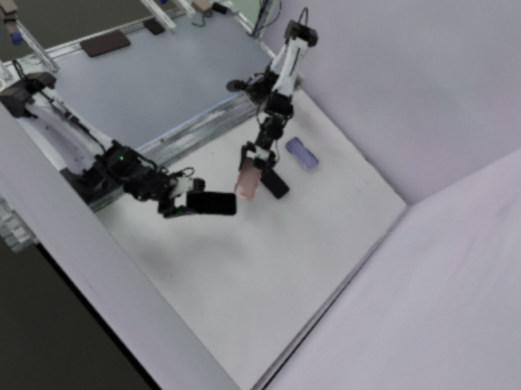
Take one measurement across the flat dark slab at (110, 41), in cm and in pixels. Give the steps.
Real size: about 16.5 cm
Edge pixels: (84, 50), (126, 36)
Size in pixels = sqrt((126 - 84)^2 + (50 - 36)^2) = 44 px
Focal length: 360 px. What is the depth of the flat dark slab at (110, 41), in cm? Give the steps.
Depth = focal length * real size / size in pixels = 360 * 16.5 / 44 = 135.0 cm
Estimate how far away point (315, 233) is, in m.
1.356
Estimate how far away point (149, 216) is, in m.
1.159
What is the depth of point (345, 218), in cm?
143.8
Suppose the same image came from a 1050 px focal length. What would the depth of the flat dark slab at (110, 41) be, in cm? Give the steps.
Depth = focal length * real size / size in pixels = 1050 * 16.5 / 44 = 393.8 cm
